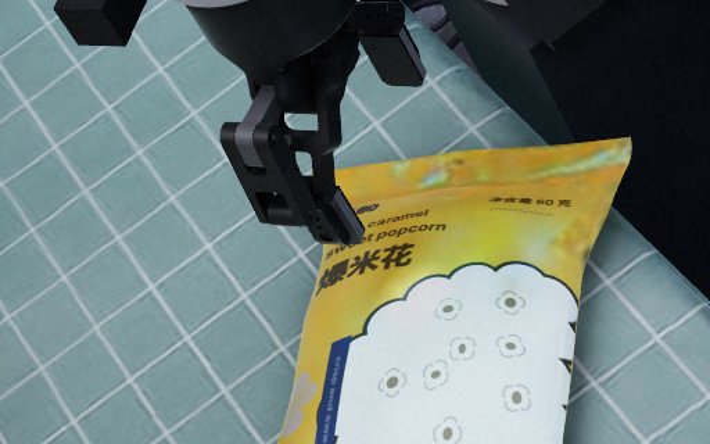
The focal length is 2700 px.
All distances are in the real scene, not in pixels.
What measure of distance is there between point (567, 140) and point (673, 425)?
0.309 metres

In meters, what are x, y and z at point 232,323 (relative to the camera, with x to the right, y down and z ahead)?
(-0.067, 0.056, 1.476)

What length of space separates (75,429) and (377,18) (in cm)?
36.2

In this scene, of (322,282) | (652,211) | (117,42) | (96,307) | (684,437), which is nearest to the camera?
(117,42)

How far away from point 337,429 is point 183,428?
0.128m

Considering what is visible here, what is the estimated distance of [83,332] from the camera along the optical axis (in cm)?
151.4

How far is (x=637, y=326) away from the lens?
137.3 centimetres

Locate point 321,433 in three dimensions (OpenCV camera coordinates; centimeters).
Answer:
(-1.7, 10.6, 135.4)

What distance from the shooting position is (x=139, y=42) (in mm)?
1638

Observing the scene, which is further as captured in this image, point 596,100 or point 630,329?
point 596,100

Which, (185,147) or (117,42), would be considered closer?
(117,42)

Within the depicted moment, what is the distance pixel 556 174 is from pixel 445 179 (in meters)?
0.063

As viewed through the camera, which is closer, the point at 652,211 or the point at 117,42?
the point at 117,42

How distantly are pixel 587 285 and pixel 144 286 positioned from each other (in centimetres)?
26.6

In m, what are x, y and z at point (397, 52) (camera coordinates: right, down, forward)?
(0.020, -0.080, 1.265)

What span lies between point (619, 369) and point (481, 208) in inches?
4.44

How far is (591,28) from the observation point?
5.025 feet

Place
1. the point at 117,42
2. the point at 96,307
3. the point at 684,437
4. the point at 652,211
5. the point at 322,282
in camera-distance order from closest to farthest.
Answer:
1. the point at 117,42
2. the point at 684,437
3. the point at 322,282
4. the point at 96,307
5. the point at 652,211

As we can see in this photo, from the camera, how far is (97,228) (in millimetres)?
1558

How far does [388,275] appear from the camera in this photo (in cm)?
138.2

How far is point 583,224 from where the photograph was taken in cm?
138.8

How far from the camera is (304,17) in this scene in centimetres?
114.3

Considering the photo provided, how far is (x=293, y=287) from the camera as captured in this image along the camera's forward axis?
1475 millimetres
